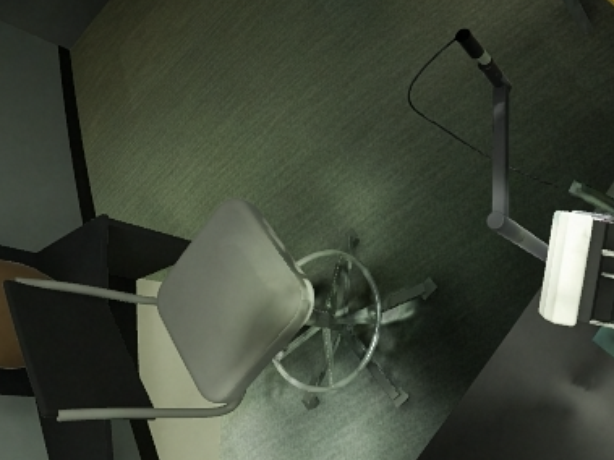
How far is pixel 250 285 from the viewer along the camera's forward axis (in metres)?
1.631

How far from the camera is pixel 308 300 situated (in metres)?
1.548

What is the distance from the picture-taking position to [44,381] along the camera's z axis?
139.8 centimetres

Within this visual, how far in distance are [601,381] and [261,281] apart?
87.9 cm

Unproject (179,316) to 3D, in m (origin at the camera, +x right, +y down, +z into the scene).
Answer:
(-0.363, 0.236, 1.785)

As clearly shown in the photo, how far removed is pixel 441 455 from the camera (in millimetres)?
1148

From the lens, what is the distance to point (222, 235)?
5.708 ft

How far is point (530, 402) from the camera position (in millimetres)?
1064

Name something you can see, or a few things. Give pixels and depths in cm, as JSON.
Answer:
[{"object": "chair", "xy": [258, 313], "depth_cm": 159.2}]

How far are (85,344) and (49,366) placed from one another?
0.165m

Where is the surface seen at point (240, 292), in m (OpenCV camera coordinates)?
(-0.171, 0.157, 1.648)

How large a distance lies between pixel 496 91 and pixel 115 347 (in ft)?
3.962

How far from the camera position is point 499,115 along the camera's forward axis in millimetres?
941

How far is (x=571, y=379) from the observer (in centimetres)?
102.7
